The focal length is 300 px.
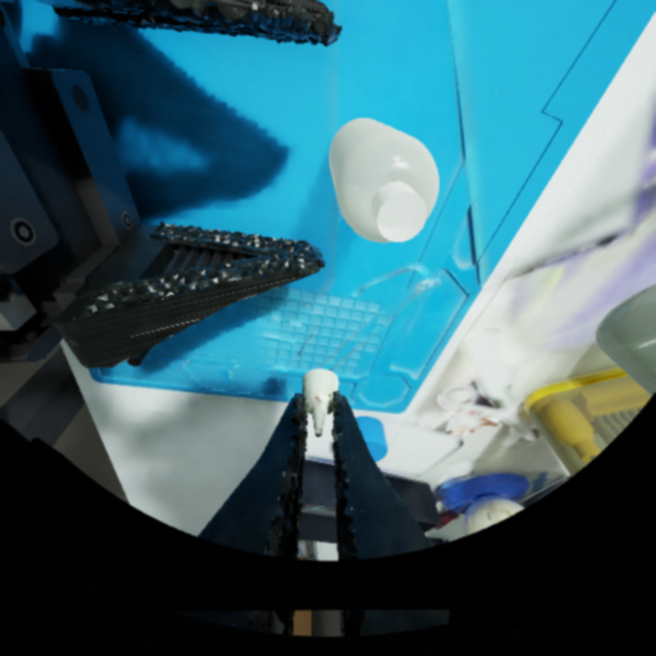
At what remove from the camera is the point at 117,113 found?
0.11m

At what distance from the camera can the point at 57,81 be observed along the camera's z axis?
83 mm

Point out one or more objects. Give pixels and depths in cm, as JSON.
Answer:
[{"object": "small white bottle", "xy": [400, 167], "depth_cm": 6.8}]

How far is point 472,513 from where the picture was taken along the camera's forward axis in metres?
0.31

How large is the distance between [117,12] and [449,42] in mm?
102

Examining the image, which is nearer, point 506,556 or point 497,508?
point 506,556

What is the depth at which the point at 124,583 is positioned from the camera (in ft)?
0.05

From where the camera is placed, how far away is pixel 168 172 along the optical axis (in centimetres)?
12.5

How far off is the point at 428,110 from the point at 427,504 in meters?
0.33

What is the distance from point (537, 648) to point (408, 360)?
0.634 feet

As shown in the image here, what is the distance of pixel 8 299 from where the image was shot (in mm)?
83

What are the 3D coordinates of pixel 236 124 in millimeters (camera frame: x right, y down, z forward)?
(-36, -79, 116)

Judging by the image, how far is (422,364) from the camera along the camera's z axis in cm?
20.3

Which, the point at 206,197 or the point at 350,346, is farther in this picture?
the point at 350,346

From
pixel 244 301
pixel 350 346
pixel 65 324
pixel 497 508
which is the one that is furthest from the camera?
pixel 497 508

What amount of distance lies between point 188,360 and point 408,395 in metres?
0.16

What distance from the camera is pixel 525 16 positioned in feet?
0.33

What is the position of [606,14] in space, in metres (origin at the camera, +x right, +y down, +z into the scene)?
(0.094, -0.105, 0.099)
